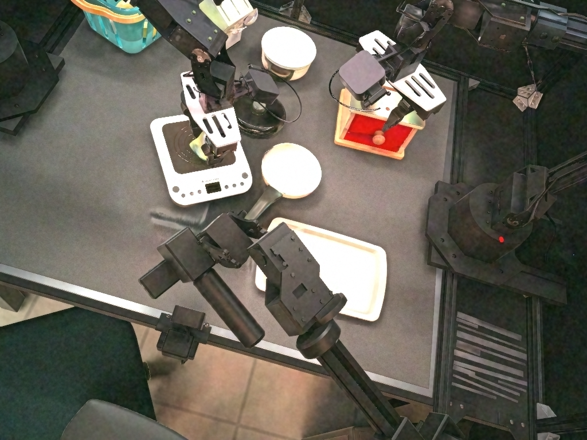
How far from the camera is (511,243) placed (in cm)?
81.3

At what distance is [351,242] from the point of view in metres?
0.858

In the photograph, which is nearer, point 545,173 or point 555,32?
point 555,32

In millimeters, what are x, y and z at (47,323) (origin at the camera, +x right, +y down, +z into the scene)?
(-469, 198, 904)

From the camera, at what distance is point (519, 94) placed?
1130 mm

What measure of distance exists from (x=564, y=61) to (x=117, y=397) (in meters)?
1.139

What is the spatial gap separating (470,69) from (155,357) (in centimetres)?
117.8

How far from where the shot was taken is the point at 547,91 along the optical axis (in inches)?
43.53

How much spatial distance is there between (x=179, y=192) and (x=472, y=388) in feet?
1.952

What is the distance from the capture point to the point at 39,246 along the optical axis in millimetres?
752

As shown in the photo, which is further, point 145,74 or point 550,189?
point 145,74

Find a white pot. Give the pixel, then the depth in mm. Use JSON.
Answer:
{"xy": [286, 47], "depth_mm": 1055}

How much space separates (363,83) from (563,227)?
547mm

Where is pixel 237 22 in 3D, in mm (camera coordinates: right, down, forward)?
(-112, -399, 955)

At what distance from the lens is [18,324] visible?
89.9 centimetres

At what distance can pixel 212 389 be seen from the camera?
56.01 inches

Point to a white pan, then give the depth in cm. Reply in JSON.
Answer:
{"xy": [286, 167], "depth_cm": 91.5}

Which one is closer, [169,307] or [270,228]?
[169,307]

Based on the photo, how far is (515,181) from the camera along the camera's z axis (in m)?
0.802
